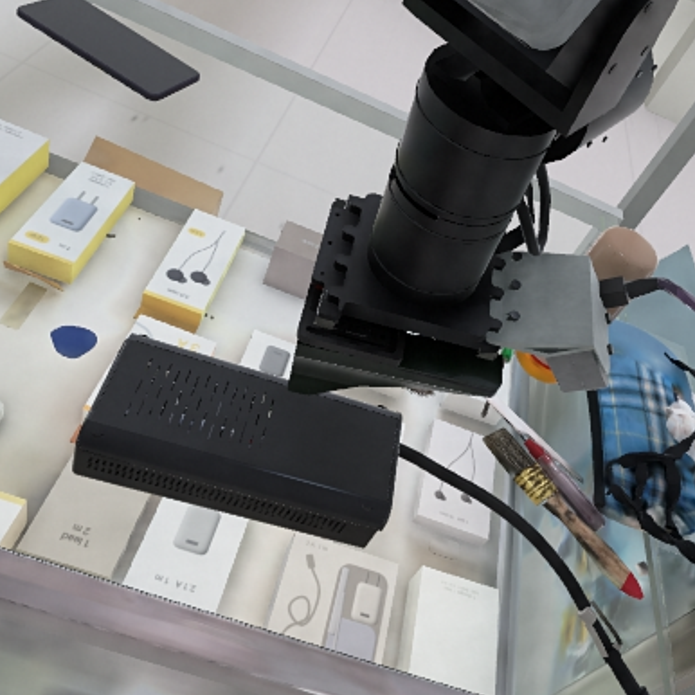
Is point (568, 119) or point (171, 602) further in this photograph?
point (171, 602)

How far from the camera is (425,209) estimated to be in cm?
29.7

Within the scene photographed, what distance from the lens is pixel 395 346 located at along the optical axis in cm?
34.5

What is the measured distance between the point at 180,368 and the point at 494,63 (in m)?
0.289

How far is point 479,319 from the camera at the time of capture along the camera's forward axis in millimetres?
340

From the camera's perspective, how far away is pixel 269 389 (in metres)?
0.473

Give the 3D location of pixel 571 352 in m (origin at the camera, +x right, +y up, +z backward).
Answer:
(0.105, -0.002, -0.334)

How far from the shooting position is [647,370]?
60.6 centimetres

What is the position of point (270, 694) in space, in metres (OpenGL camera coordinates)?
(-0.041, -0.194, -0.428)

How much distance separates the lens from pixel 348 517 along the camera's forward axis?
1.455ft

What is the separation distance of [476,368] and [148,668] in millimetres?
260

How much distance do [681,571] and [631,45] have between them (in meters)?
0.585

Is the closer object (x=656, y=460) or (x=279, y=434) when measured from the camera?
(x=279, y=434)

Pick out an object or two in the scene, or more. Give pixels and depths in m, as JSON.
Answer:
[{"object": "black plastic case", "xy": [315, 465], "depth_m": 0.448}, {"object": "paintbrush", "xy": [508, 447], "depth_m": 0.558}, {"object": "blue plaid bag", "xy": [643, 481], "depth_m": 0.521}, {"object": "black hose", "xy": [586, 613], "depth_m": 0.476}, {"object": "black phone", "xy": [92, 26], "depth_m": 0.733}]

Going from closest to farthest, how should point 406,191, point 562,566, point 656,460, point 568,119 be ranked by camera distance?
point 568,119
point 406,191
point 562,566
point 656,460

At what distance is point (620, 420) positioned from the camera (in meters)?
0.561

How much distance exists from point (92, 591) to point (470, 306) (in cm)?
25.4

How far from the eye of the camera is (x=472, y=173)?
270mm
